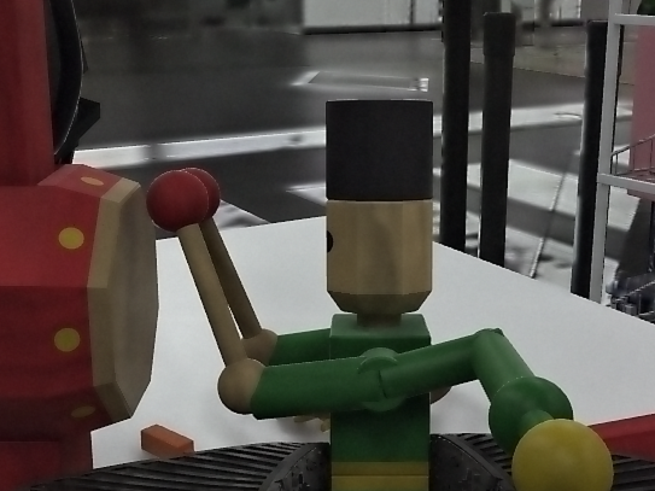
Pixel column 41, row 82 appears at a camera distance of 0.143m.
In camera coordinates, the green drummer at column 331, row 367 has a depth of 0.135m.
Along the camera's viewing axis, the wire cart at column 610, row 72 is 1.822m out.
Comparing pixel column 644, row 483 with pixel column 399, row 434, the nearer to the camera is pixel column 644, row 483.
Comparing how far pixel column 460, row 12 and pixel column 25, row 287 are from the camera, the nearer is pixel column 25, row 287.
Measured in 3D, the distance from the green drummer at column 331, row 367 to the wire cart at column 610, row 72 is 1.780m.
